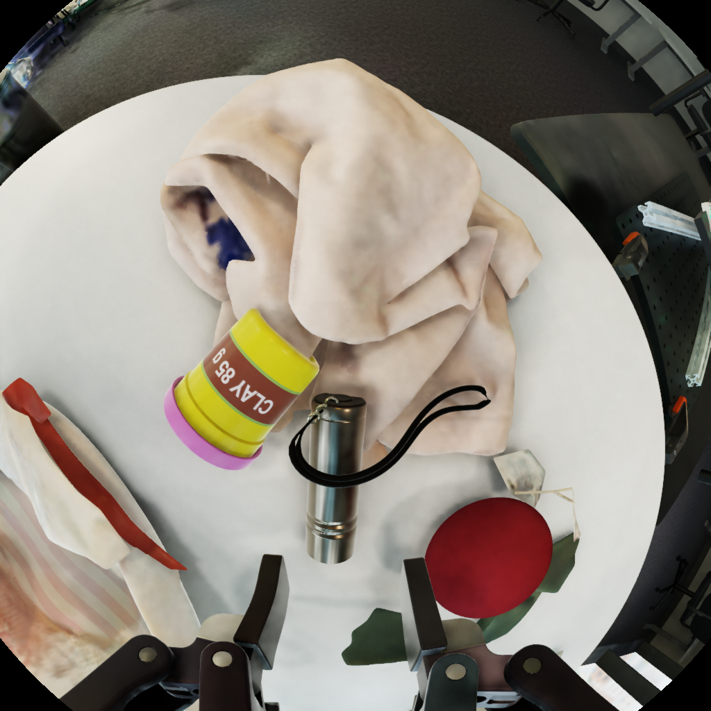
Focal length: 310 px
- How much distance lies between the yellow container @ x=256, y=371 and the red toy plant @ x=468, y=572, point to point? Give it in millimeters.
= 128
- Between point x=345, y=458 and the yellow container @ x=256, y=371, which is at greater depth?
= point x=345, y=458
- Estimate depth: the red toy plant @ x=468, y=572. Give it in millimeters.
= 113
- Depth reading at point x=447, y=243? Give it in millimeters.
= 118
- Which of point x=346, y=259 and point x=365, y=521 is at the front, depth-wise?
= point x=346, y=259
- From this vantage point, how far off is point x=375, y=219? Give it in millimeters.
= 99
